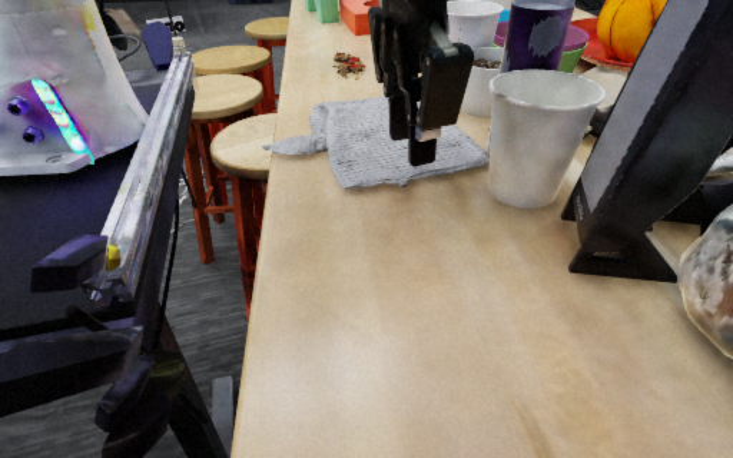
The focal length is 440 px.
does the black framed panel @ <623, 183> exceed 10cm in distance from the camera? Yes.
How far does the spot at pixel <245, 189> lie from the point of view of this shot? As far as I can tell, the spot at pixel <245, 189> is 114.3cm from the camera.
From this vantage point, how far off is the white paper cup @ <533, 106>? From the lens, the white paper cup @ <533, 106> is about 29.1cm away.
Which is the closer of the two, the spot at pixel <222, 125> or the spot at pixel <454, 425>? For the spot at pixel <222, 125> versus the spot at pixel <454, 425>, closer to the camera is the spot at pixel <454, 425>.
